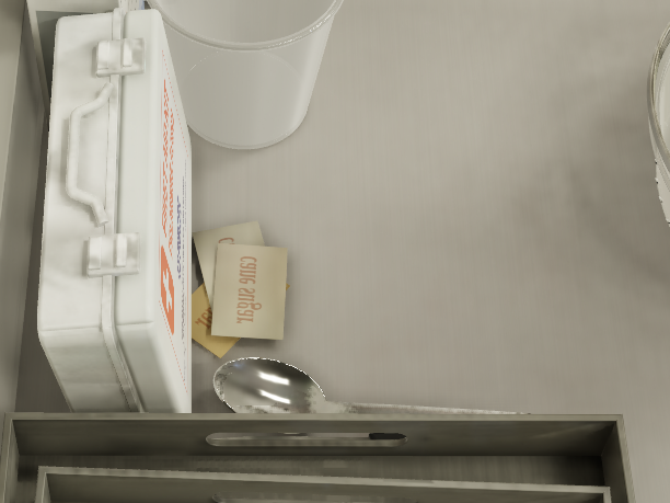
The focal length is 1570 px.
<question>In the real world, how wide is the sugar packet at (245, 272), in centimeters?</question>
<answer>About 3.9 cm, judging by the image.</answer>
<question>What distance is the sugar packet at (245, 272) from the camera at, in centimeters?</question>
<answer>Approximately 87.0 cm.</answer>
